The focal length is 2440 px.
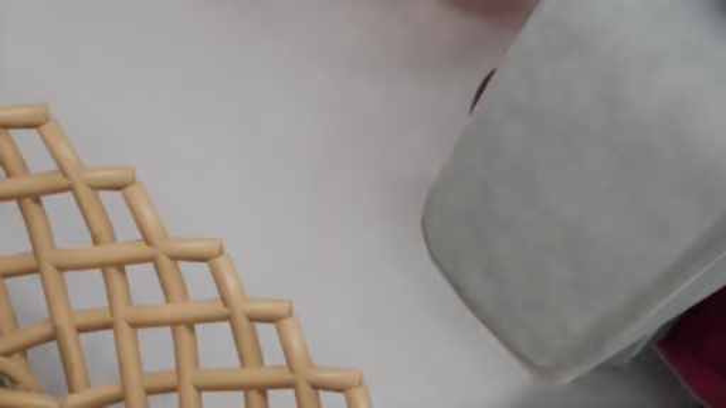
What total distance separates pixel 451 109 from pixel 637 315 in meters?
0.162

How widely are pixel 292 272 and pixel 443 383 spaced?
1.46 inches

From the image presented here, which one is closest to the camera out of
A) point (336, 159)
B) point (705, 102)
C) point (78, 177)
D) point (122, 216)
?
point (705, 102)

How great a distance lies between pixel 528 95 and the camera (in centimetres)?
37.4

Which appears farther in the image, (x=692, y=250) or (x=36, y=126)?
(x=36, y=126)

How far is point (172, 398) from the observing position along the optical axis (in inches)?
17.83

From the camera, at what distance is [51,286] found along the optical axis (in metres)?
0.406

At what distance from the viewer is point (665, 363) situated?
0.509 m

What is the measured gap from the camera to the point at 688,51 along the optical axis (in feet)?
1.183

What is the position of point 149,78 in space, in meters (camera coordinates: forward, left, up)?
(0.502, 0.044, 0.026)

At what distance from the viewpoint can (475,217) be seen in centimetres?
38.8

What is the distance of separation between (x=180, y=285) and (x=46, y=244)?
0.95 inches

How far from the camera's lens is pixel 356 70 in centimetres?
52.8

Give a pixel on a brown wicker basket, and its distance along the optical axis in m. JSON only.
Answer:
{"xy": [56, 261], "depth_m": 0.406}

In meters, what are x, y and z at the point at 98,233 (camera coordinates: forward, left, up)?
(0.404, 0.044, -0.005)

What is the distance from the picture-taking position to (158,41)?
509 millimetres

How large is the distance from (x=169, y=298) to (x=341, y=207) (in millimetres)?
103

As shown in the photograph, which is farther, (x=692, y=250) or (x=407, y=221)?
(x=407, y=221)
